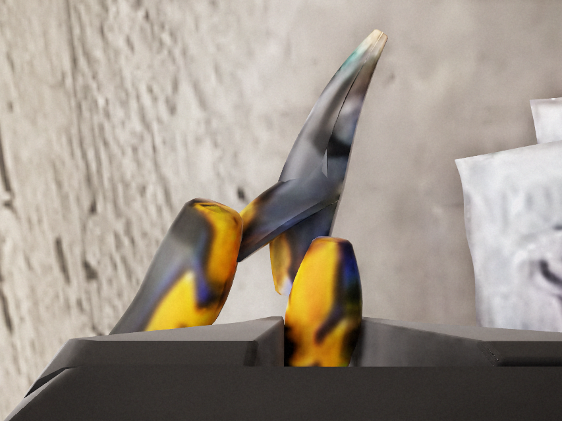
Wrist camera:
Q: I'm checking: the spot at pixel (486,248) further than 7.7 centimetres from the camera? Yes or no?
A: Yes
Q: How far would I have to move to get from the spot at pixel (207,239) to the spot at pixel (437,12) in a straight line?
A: I'd say 7.3 centimetres.
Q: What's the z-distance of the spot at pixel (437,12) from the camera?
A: Around 13.3 centimetres.
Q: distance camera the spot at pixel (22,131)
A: The depth is 16.1 centimetres.
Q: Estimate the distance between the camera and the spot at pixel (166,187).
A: That's 15.3 centimetres.
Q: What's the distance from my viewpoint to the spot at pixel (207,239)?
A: The camera is 10.4 centimetres from the spot at pixel (207,239).
